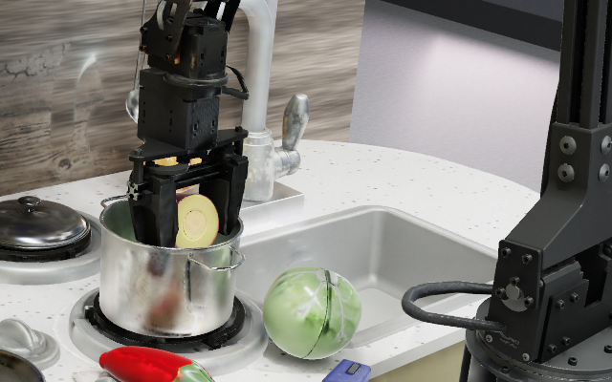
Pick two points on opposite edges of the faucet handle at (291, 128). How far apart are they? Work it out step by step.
Physical span ≈ 7.2 cm
Edge pixels: (284, 175), (298, 92)
Span in the image = √((298 - 284)² + (175 - 92)²) = 84 px
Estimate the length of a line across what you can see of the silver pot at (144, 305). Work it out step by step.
Physical span ≈ 8.7 cm
Edge pixels: (100, 258), (235, 283)
Span in the image = √((235 - 100)² + (283 - 258)²) = 137 px
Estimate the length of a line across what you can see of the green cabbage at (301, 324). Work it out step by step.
Physical span ≈ 5.9 cm
Edge pixels: (296, 356), (311, 266)
Span in the image = √((311 - 296)² + (356 - 266)²) = 91 px
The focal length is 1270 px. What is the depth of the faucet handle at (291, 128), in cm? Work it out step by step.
Depth = focal length × physical span / span in the image = 1270 × 7.2 / 84 = 108.9 cm
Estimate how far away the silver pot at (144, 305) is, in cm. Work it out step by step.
Depth = focal length × physical span / span in the image = 1270 × 8.7 / 137 = 80.6 cm
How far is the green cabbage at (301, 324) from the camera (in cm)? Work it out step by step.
Depth = focal length × physical span / span in the image = 1270 × 5.9 / 91 = 82.3 cm
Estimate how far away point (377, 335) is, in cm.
88.4
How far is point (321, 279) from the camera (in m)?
0.816
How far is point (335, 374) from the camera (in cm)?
67.0
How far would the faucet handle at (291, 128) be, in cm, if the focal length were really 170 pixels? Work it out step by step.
Depth = focal length × physical span / span in the image = 170 × 7.2 / 84 = 14.6 cm
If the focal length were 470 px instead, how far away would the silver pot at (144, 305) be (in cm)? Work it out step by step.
Depth = focal length × physical span / span in the image = 470 × 8.7 / 137 = 29.8 cm
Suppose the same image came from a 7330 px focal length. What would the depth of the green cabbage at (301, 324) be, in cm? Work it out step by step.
Depth = focal length × physical span / span in the image = 7330 × 5.9 / 91 = 475.2 cm
